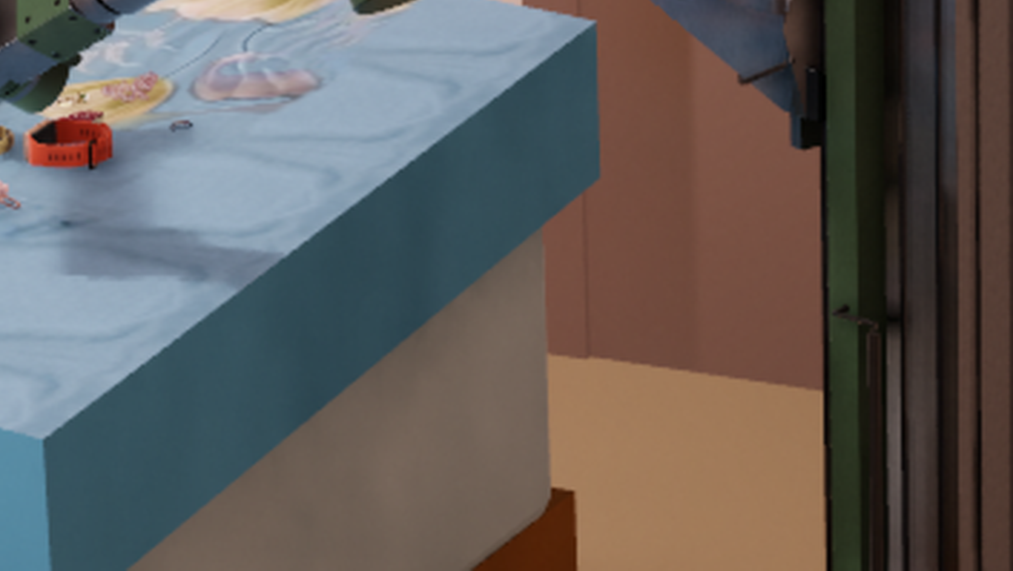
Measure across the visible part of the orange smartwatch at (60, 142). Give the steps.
Actual size ≈ 7.4 cm
Endpoints: (23, 140), (111, 145)
Size in the image = sqrt((111 - 23)^2 + (145 - 140)^2) = 88 px
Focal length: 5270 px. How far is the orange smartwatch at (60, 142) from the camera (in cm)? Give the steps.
Depth = focal length * actual size / size in the image = 5270 * 7.4 / 88 = 443.2 cm
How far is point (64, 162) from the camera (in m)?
4.433
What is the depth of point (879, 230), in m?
4.099
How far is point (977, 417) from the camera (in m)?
4.098
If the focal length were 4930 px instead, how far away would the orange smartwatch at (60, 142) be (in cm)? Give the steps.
Depth = focal length * actual size / size in the image = 4930 * 7.4 / 88 = 414.6 cm
